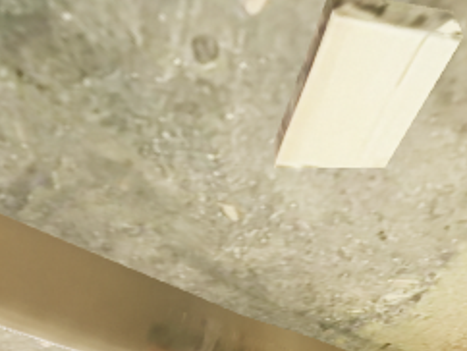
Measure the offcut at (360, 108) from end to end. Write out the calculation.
Actual span ≈ 4.9 cm
Edge pixels: (338, 167), (400, 2)
Apparent span = √((400 − 338)² + (167 − 2)²) = 176 px
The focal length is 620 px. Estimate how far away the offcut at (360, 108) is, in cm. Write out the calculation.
Depth = focal length × actual span ÷ apparent span = 620 × 4.9 ÷ 176 = 17.3 cm
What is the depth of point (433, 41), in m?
0.156
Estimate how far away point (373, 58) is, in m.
0.159
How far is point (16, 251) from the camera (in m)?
0.198
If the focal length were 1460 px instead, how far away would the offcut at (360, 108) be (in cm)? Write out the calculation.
Depth = focal length × actual span ÷ apparent span = 1460 × 4.9 ÷ 176 = 40.6 cm
